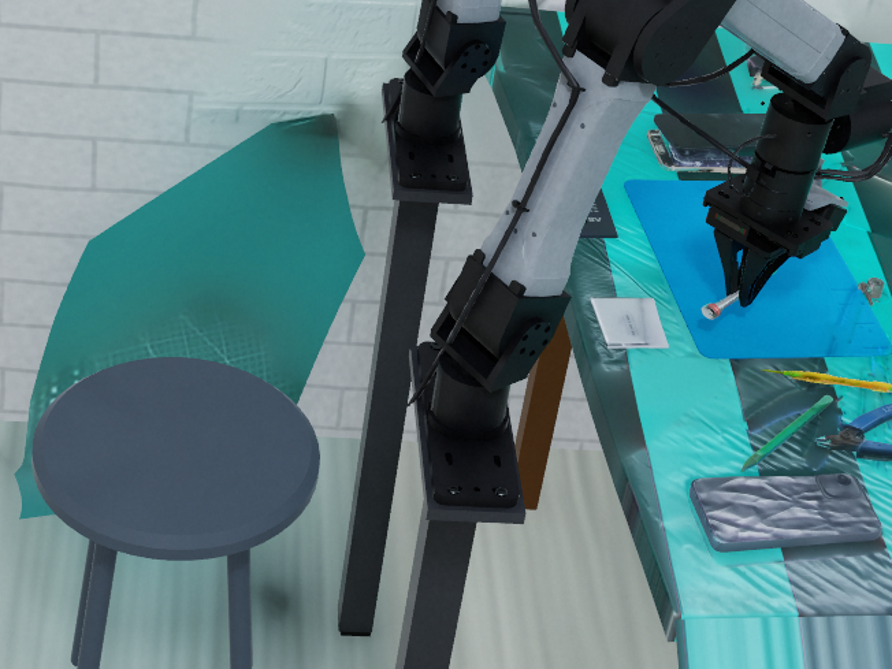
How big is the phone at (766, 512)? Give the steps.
True size ~ 15.3 cm
Edge pixels: (697, 516), (872, 506)
Apparent size = sqrt((872 - 697)**2 + (516 - 506)**2) = 175 px
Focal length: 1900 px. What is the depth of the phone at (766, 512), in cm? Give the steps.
Distance = focal length * true size / apparent size = 1900 * 15.3 / 175 = 166.1 cm
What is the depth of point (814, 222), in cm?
169.7
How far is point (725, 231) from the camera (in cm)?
170.3
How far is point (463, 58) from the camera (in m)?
1.882
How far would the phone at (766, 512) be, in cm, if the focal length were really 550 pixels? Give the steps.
Distance = focal length * true size / apparent size = 550 * 15.3 / 175 = 48.1 cm
